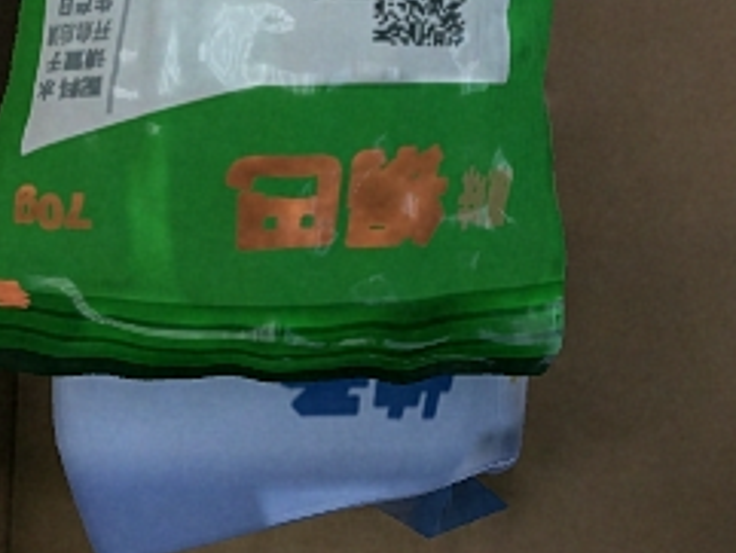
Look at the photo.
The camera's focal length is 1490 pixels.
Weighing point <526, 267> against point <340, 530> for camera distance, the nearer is point <526, 267>.
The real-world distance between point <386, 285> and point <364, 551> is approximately 128 mm.
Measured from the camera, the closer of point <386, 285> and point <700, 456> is point <386, 285>.
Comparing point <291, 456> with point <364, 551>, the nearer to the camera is point <291, 456>.
